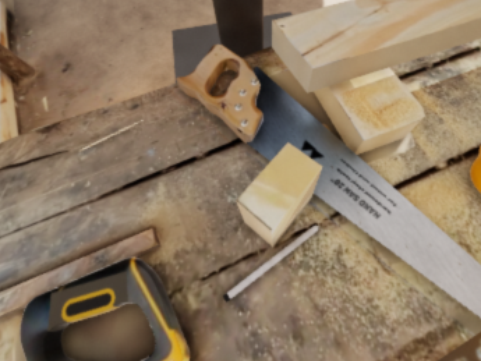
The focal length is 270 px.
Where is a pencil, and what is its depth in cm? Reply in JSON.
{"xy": [227, 294], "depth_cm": 29.5}
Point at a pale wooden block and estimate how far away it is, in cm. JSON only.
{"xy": [388, 103], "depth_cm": 35.7}
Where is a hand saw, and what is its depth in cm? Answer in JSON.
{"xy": [410, 239], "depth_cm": 30.6}
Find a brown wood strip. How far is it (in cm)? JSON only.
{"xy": [17, 301], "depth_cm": 29.5}
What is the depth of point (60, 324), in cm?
27.2
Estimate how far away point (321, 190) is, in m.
0.341
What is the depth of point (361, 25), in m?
0.355
